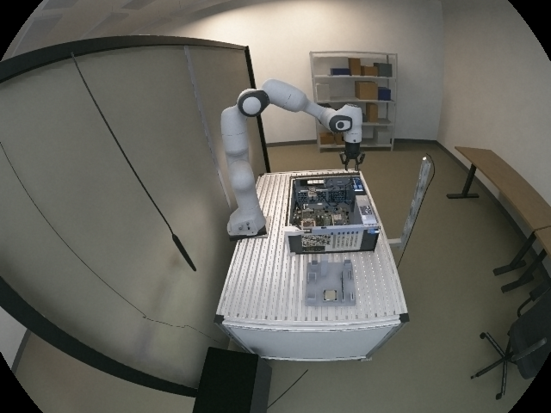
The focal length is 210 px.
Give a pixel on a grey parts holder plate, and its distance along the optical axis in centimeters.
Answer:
[323,272], 86.8 centimeters

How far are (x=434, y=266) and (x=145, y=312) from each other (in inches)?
88.29

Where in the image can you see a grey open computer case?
[317,231]

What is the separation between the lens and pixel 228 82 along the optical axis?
1569 mm

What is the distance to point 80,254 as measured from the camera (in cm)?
41.5

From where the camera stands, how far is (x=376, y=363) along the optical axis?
1.107m

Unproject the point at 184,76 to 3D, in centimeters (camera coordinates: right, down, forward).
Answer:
(-49.1, -70.5, 93.9)

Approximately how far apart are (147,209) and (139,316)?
1.356 ft

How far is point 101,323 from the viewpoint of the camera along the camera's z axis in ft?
1.423

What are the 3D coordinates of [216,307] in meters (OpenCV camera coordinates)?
(-0.381, 0.654, 1.246)

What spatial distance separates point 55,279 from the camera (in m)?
0.317

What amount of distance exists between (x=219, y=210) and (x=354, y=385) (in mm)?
1542

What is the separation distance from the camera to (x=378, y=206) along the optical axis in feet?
7.857

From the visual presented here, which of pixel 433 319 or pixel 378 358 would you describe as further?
pixel 433 319

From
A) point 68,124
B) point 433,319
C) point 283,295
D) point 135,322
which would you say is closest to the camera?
point 68,124

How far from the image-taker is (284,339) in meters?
0.872

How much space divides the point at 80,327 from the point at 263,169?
2.581 metres

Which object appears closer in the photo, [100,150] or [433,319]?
[100,150]

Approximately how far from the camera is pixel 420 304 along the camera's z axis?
1370 millimetres
